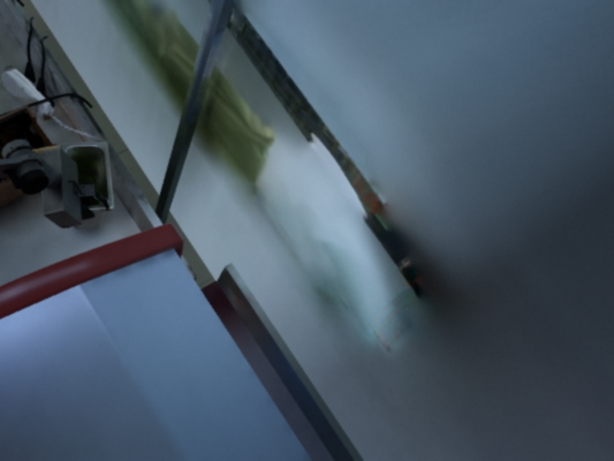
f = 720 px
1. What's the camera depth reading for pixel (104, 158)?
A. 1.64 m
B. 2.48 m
A
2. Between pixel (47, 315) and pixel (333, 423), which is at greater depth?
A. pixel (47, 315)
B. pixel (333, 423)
B
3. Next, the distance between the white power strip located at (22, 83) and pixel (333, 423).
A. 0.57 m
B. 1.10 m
B
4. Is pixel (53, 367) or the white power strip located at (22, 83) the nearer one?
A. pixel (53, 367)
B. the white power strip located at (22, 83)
A
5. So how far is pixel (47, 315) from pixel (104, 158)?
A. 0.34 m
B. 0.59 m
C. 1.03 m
B
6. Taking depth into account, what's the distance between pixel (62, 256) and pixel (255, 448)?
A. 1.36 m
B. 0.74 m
B
